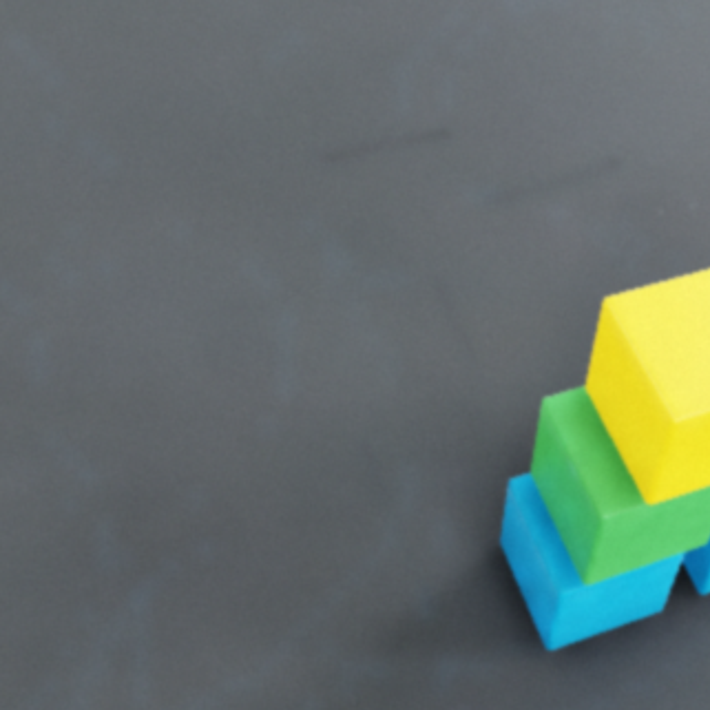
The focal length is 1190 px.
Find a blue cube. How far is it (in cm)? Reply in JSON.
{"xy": [562, 611], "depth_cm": 25.6}
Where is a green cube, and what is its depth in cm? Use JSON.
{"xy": [580, 465], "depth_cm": 23.5}
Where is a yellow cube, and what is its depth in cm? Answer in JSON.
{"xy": [691, 408], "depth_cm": 20.8}
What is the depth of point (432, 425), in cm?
31.0
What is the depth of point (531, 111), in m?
0.39
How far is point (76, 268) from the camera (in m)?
0.34
